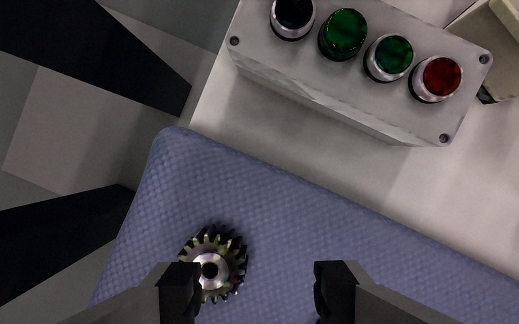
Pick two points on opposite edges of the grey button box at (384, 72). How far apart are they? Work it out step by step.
Physical size ≈ 17.0 cm
Endpoints: (239, 5), (467, 111)
Size in pixels = √((467 − 239)² + (111 − 5)²) = 251 px
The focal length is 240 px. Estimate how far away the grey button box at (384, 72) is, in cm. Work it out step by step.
Depth = focal length × physical size / size in pixels = 240 × 17.0 / 251 = 16.3 cm
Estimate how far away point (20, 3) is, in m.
0.319
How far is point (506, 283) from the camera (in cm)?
19.4
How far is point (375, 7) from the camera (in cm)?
16.0
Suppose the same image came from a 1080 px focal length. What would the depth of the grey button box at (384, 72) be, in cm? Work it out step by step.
Depth = focal length × physical size / size in pixels = 1080 × 17.0 / 251 = 73.1 cm
